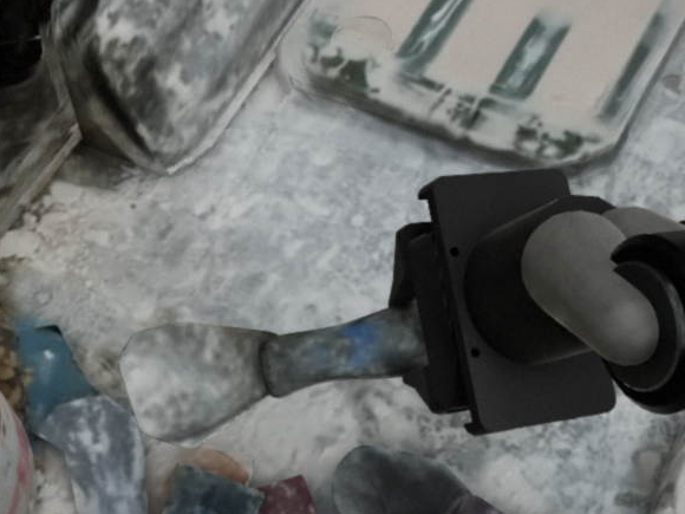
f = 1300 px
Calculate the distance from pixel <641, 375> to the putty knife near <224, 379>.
about 10.1 in
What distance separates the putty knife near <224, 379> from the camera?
about 24.3 in
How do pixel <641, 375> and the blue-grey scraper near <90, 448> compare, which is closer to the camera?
pixel <641, 375>
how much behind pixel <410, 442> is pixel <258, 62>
about 6.2 in
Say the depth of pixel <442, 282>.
about 20.0 in
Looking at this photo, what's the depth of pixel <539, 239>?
about 17.9 in
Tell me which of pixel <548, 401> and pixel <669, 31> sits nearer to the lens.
pixel <548, 401>
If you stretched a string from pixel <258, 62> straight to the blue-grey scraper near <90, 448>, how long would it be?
about 11.8 in
